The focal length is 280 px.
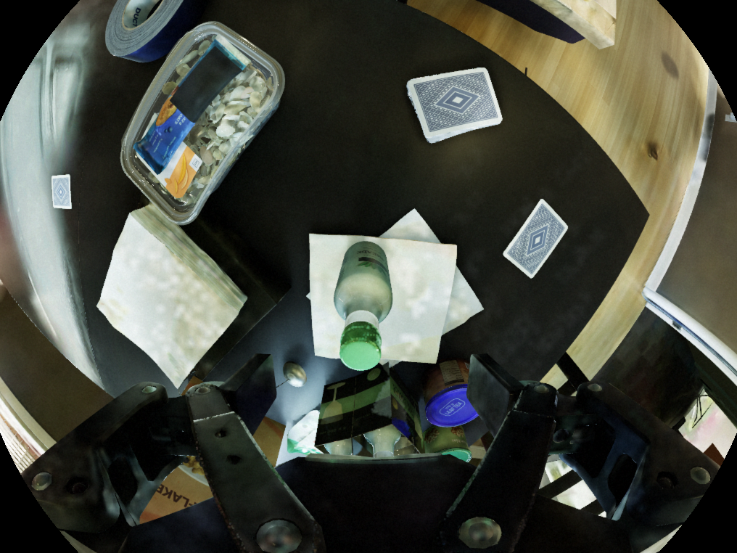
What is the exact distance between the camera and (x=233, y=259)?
0.278 meters

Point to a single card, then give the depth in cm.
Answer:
[540, 234], 29.8 cm

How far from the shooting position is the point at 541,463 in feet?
0.108

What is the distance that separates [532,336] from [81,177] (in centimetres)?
77.9

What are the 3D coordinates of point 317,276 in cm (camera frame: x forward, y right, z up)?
(31.4, -5.9, 0.0)

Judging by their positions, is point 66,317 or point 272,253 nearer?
point 272,253

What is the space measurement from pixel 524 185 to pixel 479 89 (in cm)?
12.2

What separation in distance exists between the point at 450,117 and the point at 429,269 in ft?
0.543

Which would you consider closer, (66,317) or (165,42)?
(165,42)

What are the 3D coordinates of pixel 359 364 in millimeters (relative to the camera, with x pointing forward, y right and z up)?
(159, -5, -53)

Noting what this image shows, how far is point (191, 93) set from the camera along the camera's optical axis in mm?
169

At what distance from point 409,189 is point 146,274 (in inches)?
12.10

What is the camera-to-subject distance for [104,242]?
11.94 inches

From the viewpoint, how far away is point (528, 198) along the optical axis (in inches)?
11.11

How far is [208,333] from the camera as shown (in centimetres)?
25.9

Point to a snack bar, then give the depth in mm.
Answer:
(191, 92), 168 mm

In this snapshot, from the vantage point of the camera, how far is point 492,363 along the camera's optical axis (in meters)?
0.097

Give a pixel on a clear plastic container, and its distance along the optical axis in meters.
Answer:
[255, 123], 0.194 meters

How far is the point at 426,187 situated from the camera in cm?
28.2

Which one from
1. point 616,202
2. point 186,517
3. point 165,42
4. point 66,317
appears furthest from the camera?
point 66,317
